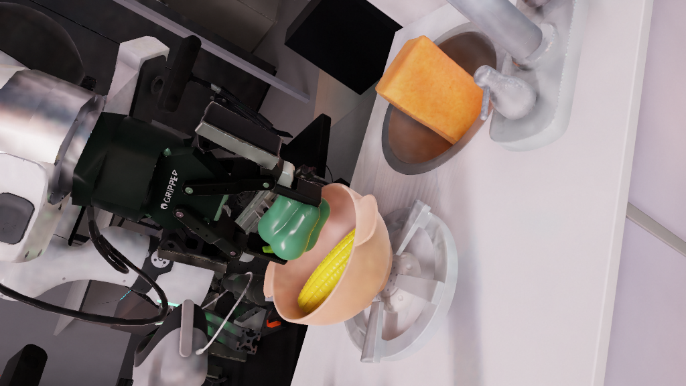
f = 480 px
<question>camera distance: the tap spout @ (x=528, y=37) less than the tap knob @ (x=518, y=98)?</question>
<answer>yep</answer>
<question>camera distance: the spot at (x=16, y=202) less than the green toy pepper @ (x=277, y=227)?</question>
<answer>yep</answer>
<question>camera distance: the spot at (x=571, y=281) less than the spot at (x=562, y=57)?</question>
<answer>yep</answer>
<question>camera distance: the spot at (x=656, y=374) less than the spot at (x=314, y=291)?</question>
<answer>yep</answer>
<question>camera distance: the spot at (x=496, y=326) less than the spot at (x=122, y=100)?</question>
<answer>yep</answer>
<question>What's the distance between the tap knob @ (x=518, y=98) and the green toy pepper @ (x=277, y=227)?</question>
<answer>It's about 20 cm.</answer>
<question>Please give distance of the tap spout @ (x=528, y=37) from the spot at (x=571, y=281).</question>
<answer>Straight line: 15 cm.</answer>
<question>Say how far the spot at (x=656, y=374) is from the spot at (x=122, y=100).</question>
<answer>Around 42 cm, point to point.</answer>
